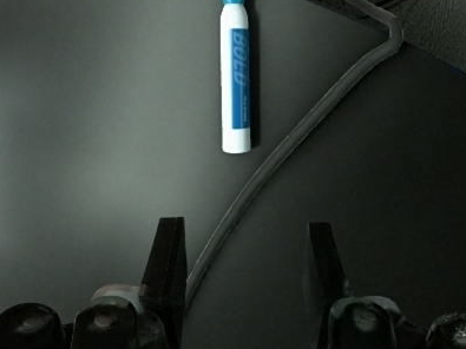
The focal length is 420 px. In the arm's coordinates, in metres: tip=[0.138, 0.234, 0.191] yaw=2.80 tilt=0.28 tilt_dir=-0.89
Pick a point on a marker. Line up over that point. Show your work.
Marker: pixel (236, 99)
Spot straight below the gripper: (304, 138)
Error right in the image ~ -0.041 m
Error up in the image ~ 0.027 m
Image right, in the arm's axes = (cos(yaw), sin(yaw)) = (cos(2.80), sin(2.80)) = (-0.942, 0.335)
Image up, in the arm's axes = (-sin(yaw), cos(yaw)) = (-0.335, -0.942)
Move = error right * image right + error up * image up = -0.041 * (-0.942, 0.335) + 0.027 * (-0.335, -0.942) = (0.030, -0.039) m
Goal = tip + move = (0.138, 0.234) + (0.030, -0.039) = (0.168, 0.195) m
Length of the move = sqrt(0.030**2 + (-0.039)**2) = 0.049 m
Lined up already (within 0.02 m)? 0.049 >= 0.02, so no
